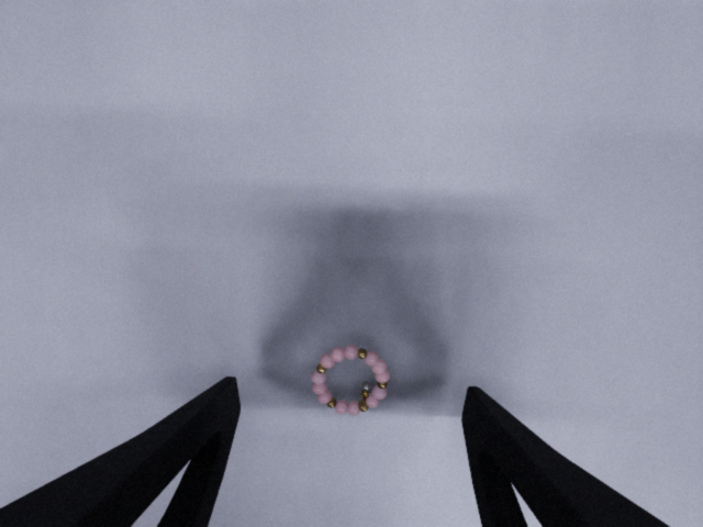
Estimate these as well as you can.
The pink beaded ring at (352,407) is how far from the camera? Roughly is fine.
5 inches.

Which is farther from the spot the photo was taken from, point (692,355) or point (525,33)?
Point (692,355).

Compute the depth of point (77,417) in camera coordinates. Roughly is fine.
5 inches.

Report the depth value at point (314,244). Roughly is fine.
4 inches.

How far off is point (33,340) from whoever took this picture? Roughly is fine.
5 inches.

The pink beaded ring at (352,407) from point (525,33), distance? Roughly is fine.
5 inches.

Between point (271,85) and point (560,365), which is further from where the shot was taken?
Point (560,365).

